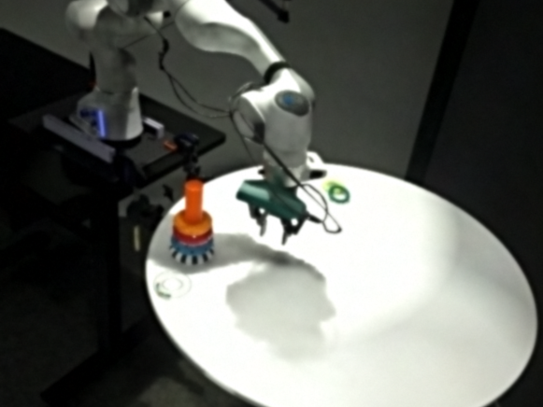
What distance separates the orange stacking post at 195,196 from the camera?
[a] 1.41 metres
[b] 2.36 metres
a
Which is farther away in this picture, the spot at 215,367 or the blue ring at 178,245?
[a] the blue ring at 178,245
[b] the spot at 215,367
a
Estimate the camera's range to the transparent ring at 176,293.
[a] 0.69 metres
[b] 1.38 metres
b
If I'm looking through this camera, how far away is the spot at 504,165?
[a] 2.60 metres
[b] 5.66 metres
a
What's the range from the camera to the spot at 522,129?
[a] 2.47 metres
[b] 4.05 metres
a
